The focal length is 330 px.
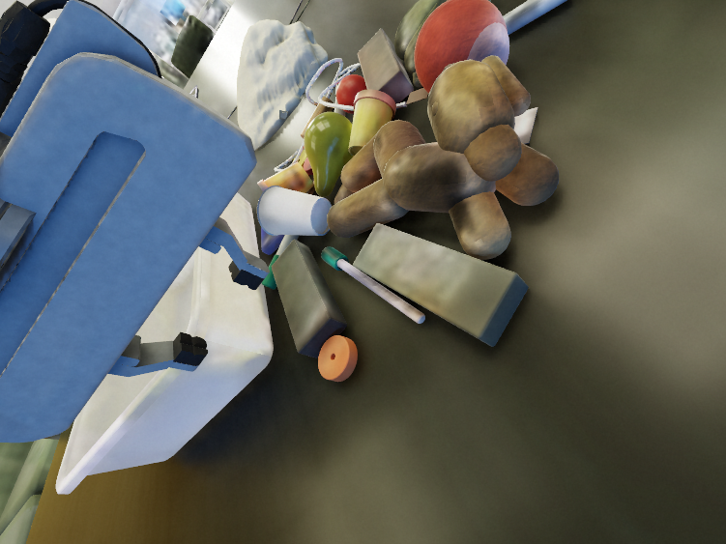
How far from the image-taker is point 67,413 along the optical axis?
17.7cm

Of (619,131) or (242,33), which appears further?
(242,33)

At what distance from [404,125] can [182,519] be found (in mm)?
445

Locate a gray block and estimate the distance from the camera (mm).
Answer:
(312, 299), 296 mm

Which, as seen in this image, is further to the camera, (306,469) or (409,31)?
(409,31)

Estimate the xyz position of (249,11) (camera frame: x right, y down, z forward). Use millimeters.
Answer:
(-552, -1274, 1587)

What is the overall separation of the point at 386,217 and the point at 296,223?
11.2 cm

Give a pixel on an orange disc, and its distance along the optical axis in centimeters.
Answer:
(337,354), 26.5 centimeters

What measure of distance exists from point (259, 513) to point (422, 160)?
30.6cm

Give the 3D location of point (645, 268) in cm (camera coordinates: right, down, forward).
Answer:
(14.0, -0.2, 16.3)

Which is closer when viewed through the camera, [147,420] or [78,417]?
[147,420]

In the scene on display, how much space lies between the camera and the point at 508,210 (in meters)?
0.225

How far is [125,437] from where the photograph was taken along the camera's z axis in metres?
0.319

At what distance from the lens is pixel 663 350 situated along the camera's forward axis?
0.482ft

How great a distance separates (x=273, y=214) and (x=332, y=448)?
9.04 inches

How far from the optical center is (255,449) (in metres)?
0.305

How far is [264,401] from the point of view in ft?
1.064

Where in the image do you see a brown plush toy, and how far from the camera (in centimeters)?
[481, 91], 19.1 centimeters

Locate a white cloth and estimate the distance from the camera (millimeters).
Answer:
(268,84), 574 millimeters

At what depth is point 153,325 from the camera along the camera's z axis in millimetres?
527

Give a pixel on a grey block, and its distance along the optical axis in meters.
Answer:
[474,301], 0.191 meters

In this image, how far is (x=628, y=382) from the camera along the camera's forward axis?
0.151 metres
